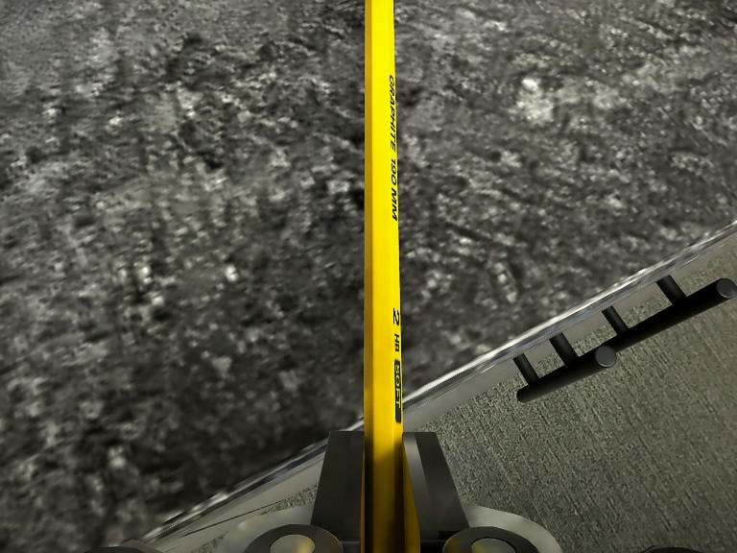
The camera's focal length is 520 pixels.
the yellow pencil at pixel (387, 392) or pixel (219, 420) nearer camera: yellow pencil at pixel (387, 392)
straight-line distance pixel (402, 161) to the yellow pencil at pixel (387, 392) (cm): 7.7
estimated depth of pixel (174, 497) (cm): 12.2
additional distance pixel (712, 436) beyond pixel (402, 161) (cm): 79.8
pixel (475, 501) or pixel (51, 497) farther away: pixel (475, 501)
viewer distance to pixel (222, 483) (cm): 12.3
